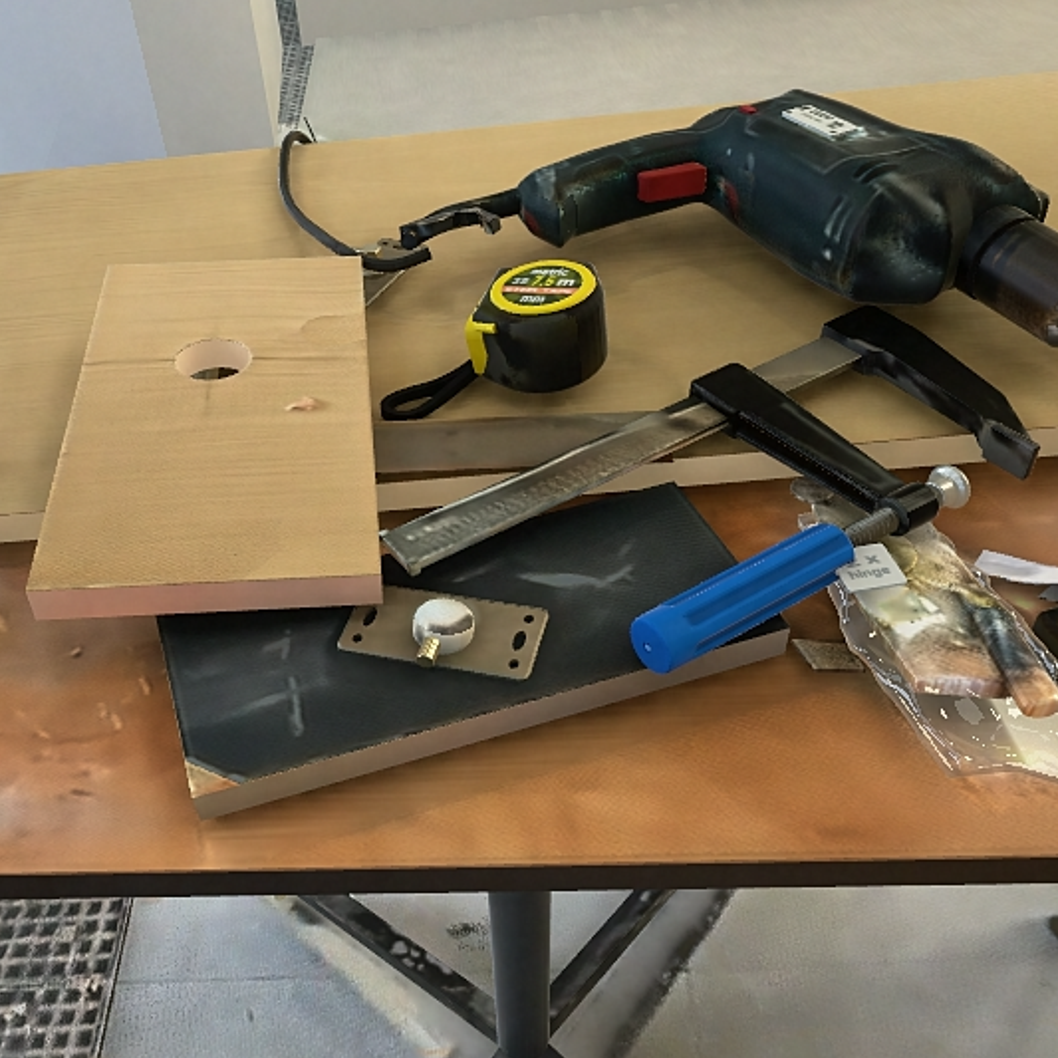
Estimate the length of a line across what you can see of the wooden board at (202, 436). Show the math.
Physical size ≈ 14.3 cm
Edges: (61, 443), (371, 428)
Size in the image = √((371 - 61)² + (443 - 428)²) = 310 px
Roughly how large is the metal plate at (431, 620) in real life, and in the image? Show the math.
Physical size ≈ 8.1 cm
Edges: (349, 615), (539, 646)
Size in the image = √((539 - 349)² + (646 - 615)²) = 193 px
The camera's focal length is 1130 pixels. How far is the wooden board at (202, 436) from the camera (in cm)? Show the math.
Depth = focal length × physical size / size in the image = 1130 × 14.3 / 310 = 52.1 cm
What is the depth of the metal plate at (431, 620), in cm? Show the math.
Depth = focal length × physical size / size in the image = 1130 × 8.1 / 193 = 47.4 cm
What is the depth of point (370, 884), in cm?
41.9
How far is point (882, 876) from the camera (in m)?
0.403
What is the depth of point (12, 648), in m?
0.510
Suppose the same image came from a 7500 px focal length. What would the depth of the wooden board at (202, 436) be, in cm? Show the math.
Depth = focal length × physical size / size in the image = 7500 × 14.3 / 310 = 346.0 cm
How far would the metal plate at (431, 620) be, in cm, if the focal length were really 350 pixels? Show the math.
Depth = focal length × physical size / size in the image = 350 × 8.1 / 193 = 14.7 cm
